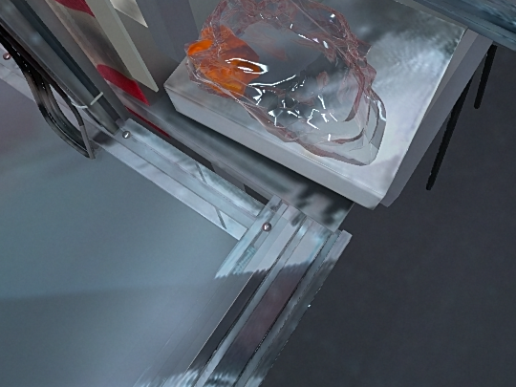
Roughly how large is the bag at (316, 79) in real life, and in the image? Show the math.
Real span ≈ 18.4 cm
Edges: (211, 14), (385, 123)
Apparent span = √((385 - 211)² + (123 - 14)²) = 205 px
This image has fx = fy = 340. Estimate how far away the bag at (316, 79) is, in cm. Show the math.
Distance from the camera = focal length · real span / apparent span = 340 · 18.4 / 205 = 30.5 cm
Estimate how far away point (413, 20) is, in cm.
36.4
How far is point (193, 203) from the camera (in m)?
0.345
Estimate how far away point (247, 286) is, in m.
0.321
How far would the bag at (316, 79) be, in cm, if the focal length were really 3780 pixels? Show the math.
Distance from the camera = focal length · real span / apparent span = 3780 · 18.4 / 205 = 339.3 cm
